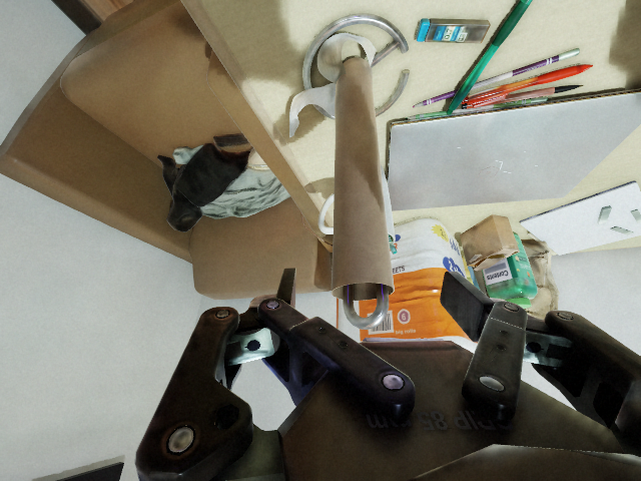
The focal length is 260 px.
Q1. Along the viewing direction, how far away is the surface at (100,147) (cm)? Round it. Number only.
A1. 81

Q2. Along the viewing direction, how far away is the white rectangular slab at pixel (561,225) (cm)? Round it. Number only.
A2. 64

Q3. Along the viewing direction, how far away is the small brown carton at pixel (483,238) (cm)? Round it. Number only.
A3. 63

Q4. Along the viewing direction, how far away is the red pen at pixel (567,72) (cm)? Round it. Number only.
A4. 32

